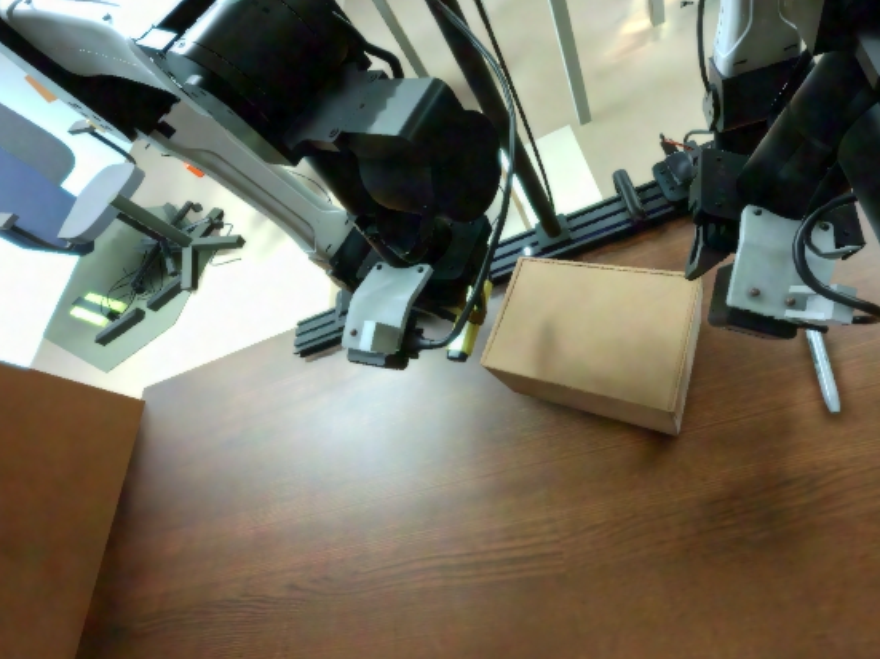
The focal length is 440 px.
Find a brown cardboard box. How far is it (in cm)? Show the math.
Position in the image: (626, 327)
Edge pixels: (498, 312), (694, 357)
Span in pixels = sqrt((694 - 498)**2 + (357 - 312)**2) = 201 px
True span ~ 19.9 cm
Distance = focal length * true span / span in pixels = 440 * 19.9 / 201 = 43.6 cm
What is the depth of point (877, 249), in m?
0.457
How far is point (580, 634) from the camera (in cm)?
40.3
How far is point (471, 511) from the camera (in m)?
0.493
